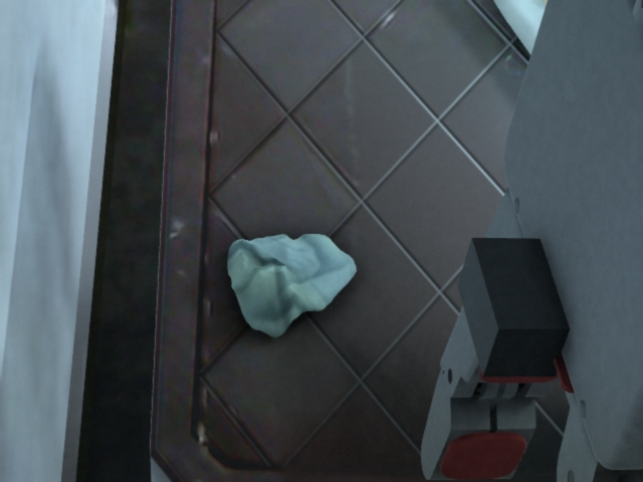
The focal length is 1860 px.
* **pixel (310, 391) depth value:** 0.96 meters
* **distance from camera to the crumpled light blue cloth near (272, 293):** 0.96 meters
* **3D dist pixel (272, 94) to the crumpled light blue cloth near (272, 293):** 0.14 meters
* **pixel (272, 44) distance to camera:** 1.05 meters
* **distance camera to pixel (342, 193):** 1.01 meters
* **depth to pixel (272, 94):** 1.04 meters
* **sensor-to-pixel (312, 336) distance:** 0.98 meters
* **pixel (635, 256) distance from lens:** 0.52 meters
